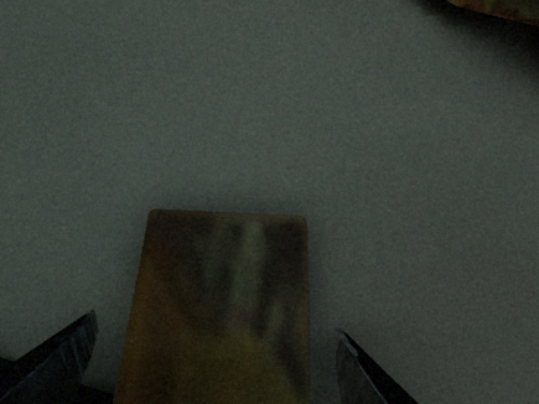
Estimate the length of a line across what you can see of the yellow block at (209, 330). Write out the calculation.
Real size ≈ 6.0 cm
Opposite edges: (126, 328), (309, 334)
Size in the image = √((309 − 126)² + (334 − 328)²) = 183 px
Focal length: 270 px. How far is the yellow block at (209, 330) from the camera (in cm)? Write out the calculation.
Depth = focal length × real size / size in the image = 270 × 6.0 / 183 = 8.9 cm
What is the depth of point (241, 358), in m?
0.084
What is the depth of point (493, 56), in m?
0.138
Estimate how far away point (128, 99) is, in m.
0.134
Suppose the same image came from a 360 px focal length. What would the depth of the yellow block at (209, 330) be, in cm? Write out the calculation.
Depth = focal length × real size / size in the image = 360 × 6.0 / 183 = 11.8 cm
